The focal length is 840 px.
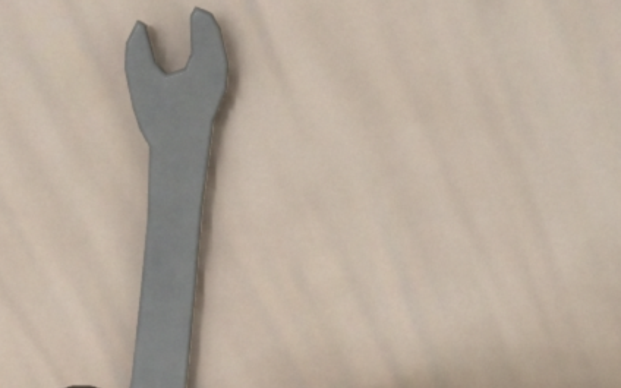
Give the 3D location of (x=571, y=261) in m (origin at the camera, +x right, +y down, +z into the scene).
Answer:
(0.049, 0.013, 0.167)

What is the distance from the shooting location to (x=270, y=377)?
16.7cm

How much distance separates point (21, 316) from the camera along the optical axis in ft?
0.526

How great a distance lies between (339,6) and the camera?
0.505 feet

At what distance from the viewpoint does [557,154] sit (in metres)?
0.163

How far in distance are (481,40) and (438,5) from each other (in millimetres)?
10

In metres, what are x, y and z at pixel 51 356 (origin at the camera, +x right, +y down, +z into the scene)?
(-0.052, 0.032, 0.162)

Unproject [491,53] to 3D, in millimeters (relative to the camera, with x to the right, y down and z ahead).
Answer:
(32, -25, 158)

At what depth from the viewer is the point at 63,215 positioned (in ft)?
0.516

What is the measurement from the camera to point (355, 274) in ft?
0.538

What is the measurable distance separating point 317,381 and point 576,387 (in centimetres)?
5.1

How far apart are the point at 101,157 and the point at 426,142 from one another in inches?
2.40

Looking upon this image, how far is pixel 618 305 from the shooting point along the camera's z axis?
0.170 meters

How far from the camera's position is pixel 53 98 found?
0.501 ft

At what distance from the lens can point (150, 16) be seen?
0.151 m
